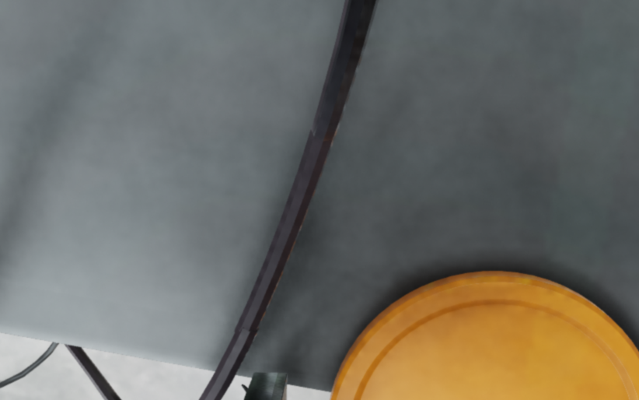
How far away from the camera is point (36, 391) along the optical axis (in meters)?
1.084

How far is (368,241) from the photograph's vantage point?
0.511 ft

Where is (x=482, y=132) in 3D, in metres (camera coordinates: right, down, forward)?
(0.033, -0.014, 0.151)

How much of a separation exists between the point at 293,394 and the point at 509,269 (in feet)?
3.101

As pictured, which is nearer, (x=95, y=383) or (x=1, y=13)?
(x=1, y=13)

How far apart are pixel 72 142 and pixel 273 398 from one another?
0.215 feet

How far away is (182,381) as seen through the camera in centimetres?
106.9

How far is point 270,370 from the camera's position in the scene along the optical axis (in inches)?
6.31

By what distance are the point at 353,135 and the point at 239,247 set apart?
1.30 inches

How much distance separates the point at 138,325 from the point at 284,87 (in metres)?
0.058

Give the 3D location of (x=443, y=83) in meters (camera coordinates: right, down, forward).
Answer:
(0.025, -0.023, 0.150)

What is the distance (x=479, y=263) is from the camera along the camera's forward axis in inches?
6.12

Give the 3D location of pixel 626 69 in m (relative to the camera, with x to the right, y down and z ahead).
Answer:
(0.061, -0.026, 0.149)

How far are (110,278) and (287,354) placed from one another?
40 millimetres

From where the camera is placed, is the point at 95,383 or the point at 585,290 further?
the point at 95,383

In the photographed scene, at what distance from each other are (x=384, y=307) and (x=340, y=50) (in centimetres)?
7.3

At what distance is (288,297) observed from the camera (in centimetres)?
15.8

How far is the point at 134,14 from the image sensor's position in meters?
0.151

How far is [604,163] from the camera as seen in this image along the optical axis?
0.151 m

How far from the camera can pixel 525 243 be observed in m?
0.155
